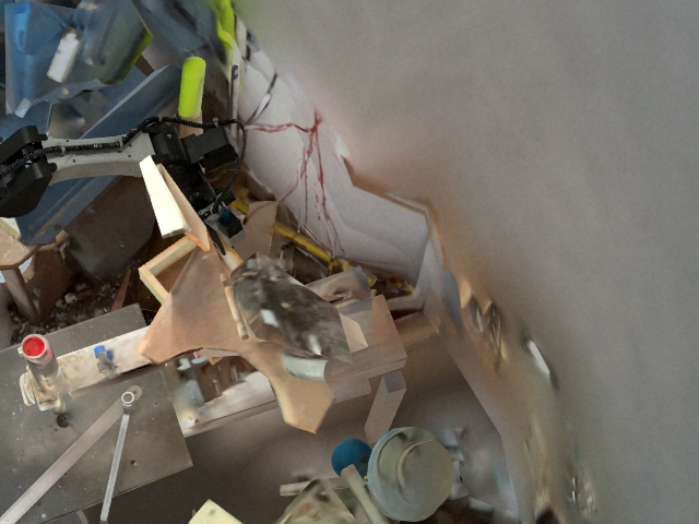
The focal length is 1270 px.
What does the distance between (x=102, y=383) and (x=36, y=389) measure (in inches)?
3.83

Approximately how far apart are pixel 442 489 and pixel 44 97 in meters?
0.874

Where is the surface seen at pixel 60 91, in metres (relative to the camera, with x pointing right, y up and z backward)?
(-0.468, 0.277, -2.060)

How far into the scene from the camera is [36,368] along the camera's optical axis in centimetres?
176.8

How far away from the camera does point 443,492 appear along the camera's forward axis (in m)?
1.894

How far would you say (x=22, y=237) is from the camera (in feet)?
7.397

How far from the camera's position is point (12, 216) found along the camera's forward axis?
197.1cm

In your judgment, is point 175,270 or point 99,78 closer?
point 99,78

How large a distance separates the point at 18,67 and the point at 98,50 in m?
0.140

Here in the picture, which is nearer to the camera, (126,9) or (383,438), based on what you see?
(383,438)

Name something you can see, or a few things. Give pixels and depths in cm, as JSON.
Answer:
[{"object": "flat metal bar", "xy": [36, 491], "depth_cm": 207.7}, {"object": "ring spanner", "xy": [126, 406], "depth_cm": 211.9}]

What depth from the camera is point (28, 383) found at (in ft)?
6.193

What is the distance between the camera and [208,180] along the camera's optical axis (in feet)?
6.926

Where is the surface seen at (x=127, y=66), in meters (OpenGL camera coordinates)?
(-0.358, 0.316, -2.047)

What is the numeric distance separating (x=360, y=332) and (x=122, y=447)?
1.552 feet

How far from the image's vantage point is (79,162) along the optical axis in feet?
6.365

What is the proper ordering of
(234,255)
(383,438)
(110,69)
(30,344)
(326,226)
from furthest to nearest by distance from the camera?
(326,226), (234,255), (110,69), (383,438), (30,344)

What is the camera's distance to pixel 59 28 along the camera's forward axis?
6.630 ft
